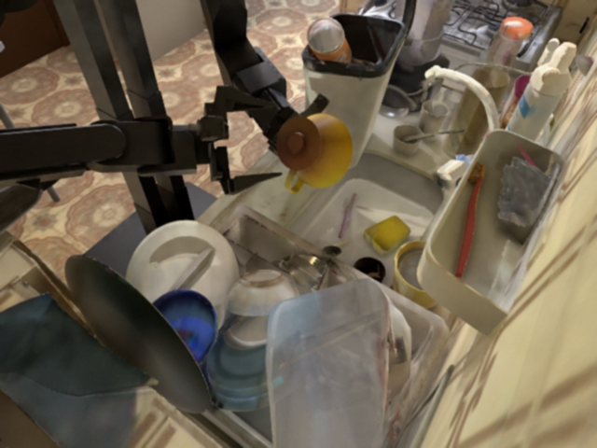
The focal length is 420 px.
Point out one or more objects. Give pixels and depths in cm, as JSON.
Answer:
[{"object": "dark teal cloth", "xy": [71, 355], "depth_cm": 52.4}, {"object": "steel wool scourer", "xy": [527, 202], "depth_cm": 50.7}, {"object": "amber container", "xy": [311, 149], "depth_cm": 62.8}, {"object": "yellow sponge", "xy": [390, 235], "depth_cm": 106.2}]

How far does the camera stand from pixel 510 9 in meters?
1.429

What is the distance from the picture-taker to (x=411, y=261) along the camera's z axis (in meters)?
0.808

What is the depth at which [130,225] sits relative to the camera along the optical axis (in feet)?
5.440

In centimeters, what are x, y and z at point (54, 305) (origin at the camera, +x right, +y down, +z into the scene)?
(-32.5, 10.9, 56.4)

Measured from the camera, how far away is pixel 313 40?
2.595 feet

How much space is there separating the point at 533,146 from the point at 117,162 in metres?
0.537

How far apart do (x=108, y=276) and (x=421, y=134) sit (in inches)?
32.04

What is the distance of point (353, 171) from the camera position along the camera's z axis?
1.184 meters

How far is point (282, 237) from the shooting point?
786 millimetres

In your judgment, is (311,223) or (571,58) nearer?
(571,58)

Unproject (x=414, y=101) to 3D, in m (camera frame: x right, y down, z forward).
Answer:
(0.319, -0.337, 1.160)

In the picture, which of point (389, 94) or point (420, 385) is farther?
point (389, 94)

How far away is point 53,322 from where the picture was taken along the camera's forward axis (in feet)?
1.793

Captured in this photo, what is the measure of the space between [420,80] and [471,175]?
0.642 metres

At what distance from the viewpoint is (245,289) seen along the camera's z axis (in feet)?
2.247

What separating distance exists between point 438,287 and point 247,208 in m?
0.464
